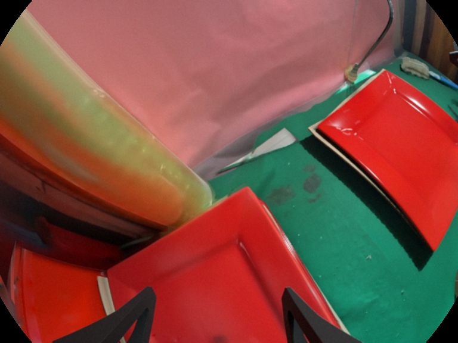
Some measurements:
Prompt: Where is the cream strip seen at <106, 299> relative to my fingertips, in my own frame? Report lengths in inches.
Response: 7 inches to the left, 5 inches down and 2 inches forward

Prompt: In end-effector terms, how much left/right and up/down until the tool tip points at pixel <166, 135>? Report lengths in inches.
Response: 4 inches to the left and 3 inches up

Prompt: Which vertical way does the arm shift, in its camera's picture, to aim straight at the thin grey rod seen at <374, 44>?
Response: up

Prompt: distance from fingertips to the red square plate seen at <365, 136>? Report lengths in inches.
Response: 11 inches

